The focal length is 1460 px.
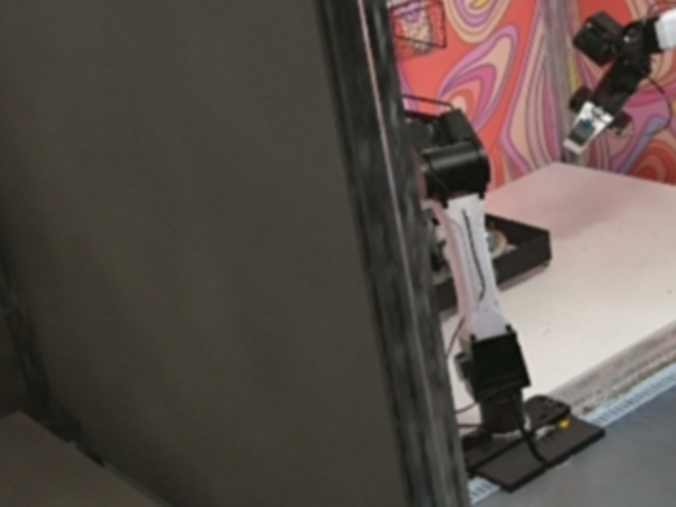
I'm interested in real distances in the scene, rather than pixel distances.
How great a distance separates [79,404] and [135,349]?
1.057 ft

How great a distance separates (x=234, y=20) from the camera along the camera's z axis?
1.50m

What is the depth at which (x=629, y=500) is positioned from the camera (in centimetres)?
183.7

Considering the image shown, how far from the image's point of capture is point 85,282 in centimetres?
210.2

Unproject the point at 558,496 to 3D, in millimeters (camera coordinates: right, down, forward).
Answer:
(284, 314, 1874)

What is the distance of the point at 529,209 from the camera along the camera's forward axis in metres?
2.81

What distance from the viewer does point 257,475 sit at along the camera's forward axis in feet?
6.11

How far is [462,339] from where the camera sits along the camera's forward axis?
1993mm

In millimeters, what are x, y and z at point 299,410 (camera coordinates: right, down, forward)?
(-45, 184, 1700)

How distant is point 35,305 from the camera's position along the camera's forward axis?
7.588ft

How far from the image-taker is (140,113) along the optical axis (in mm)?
1754

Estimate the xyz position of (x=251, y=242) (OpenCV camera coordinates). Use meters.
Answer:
(-0.097, -0.012, 1.644)

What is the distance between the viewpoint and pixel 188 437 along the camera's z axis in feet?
6.57
